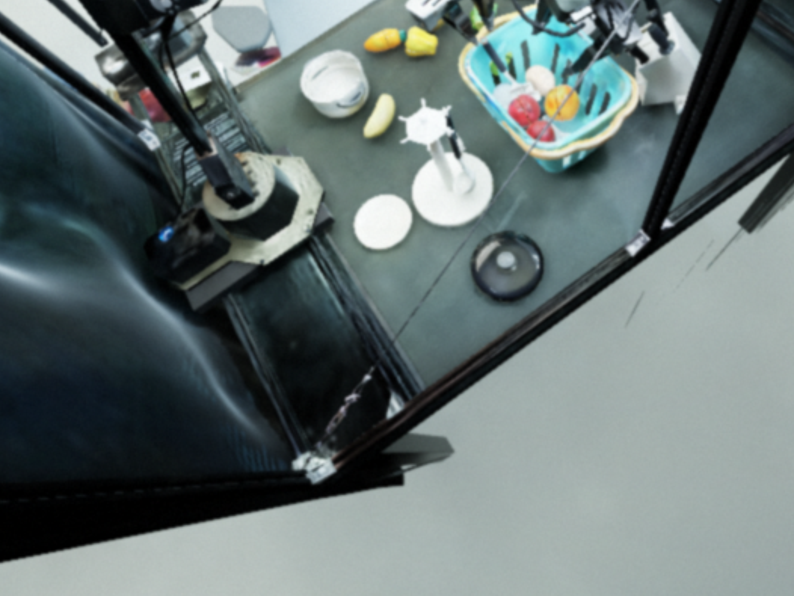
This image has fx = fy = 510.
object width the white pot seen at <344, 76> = 117 mm
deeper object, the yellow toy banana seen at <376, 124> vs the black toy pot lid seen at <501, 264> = the yellow toy banana
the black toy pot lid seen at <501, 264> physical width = 117 mm
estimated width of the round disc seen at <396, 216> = 97 mm
